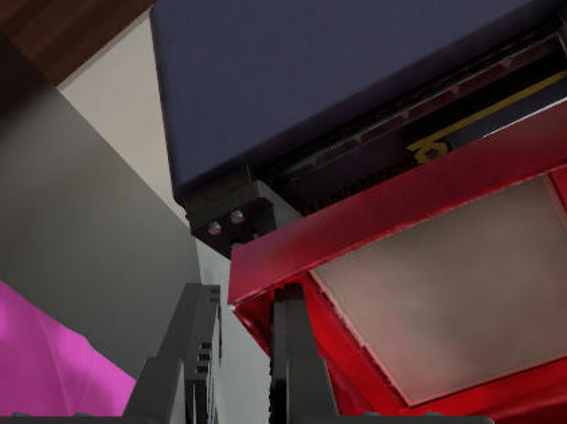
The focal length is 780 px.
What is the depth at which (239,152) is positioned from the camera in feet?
0.743

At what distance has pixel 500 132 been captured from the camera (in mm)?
150

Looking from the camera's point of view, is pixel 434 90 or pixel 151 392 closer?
pixel 151 392

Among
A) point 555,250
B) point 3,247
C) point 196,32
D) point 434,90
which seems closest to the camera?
point 555,250

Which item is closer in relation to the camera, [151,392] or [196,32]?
[151,392]

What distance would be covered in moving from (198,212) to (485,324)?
9.1 cm

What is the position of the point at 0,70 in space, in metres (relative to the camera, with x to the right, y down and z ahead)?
(-0.282, -0.141, 0.773)

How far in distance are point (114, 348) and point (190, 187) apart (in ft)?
1.187

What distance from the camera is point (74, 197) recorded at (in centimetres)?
70.8

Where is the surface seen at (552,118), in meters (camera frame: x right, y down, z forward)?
(0.050, -0.017, 0.144)

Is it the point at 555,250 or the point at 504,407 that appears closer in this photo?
the point at 555,250

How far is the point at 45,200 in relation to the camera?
64.3cm

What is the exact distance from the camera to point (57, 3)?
1.673 meters

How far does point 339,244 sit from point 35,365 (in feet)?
1.161

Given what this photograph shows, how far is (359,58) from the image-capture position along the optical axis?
0.219m

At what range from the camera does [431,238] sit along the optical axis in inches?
6.55

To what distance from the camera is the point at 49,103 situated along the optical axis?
2.745ft

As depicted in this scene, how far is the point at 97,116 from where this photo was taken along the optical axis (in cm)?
183.2

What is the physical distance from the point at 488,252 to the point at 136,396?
8.7 cm

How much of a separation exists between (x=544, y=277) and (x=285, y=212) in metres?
0.084

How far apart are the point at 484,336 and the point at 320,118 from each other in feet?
0.249

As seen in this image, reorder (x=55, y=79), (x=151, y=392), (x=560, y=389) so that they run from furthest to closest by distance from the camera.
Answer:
1. (x=55, y=79)
2. (x=560, y=389)
3. (x=151, y=392)

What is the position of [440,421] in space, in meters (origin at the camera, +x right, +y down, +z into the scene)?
(0.020, 0.026, 0.098)
